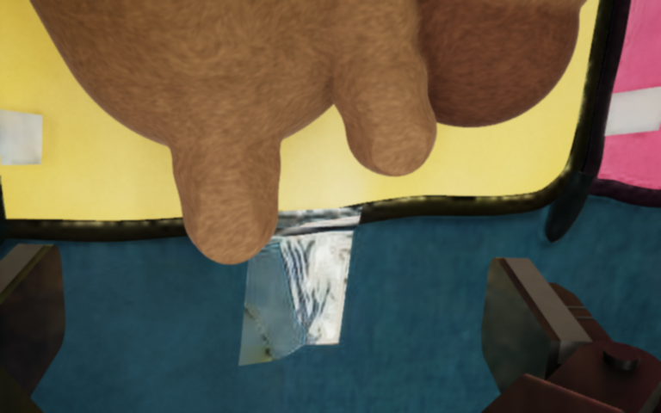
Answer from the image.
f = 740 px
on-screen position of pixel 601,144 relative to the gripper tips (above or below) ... Above.
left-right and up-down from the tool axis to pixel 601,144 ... 6.3 in right, 1.0 in down.
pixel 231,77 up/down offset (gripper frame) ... 1.2 in up.
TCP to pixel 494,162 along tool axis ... 8.5 in.
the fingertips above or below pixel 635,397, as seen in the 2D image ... Above.
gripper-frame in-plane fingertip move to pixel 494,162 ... 4.0 in right, 1.3 in down.
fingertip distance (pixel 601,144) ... 10.9 in.
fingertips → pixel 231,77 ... 3.5 in.
